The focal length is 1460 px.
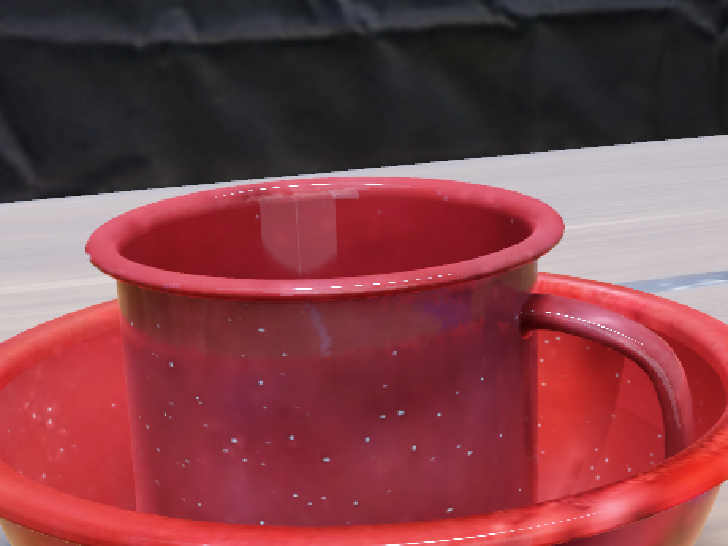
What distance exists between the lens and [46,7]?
707 millimetres

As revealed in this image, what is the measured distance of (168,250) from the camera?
30.9cm

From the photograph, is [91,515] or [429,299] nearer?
[91,515]

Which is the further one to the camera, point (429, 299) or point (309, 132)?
point (309, 132)

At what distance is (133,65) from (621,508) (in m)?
0.55

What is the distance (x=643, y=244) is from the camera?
1.957 ft

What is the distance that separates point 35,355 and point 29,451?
2.2 centimetres

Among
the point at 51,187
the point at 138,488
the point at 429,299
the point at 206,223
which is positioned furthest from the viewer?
the point at 51,187

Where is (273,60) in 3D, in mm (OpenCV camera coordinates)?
(-46, -108, 749)

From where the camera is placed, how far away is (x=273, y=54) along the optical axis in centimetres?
74.7

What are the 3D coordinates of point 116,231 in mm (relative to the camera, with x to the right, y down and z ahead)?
(-49, -8, 288)

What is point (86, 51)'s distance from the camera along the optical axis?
0.72 m

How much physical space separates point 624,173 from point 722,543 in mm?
425

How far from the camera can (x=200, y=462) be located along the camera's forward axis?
10.34 inches

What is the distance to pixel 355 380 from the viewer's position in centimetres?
25.1

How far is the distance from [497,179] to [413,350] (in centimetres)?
49.0

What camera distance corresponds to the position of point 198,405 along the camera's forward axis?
0.851ft

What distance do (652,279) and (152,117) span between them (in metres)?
0.30

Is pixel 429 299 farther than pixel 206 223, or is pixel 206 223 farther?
pixel 206 223

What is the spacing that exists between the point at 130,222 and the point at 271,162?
1.555 feet

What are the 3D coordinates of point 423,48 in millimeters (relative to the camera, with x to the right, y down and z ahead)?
(31, -118, 768)

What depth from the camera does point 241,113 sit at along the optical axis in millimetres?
754

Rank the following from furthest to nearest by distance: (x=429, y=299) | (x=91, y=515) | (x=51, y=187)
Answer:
(x=51, y=187) > (x=429, y=299) > (x=91, y=515)
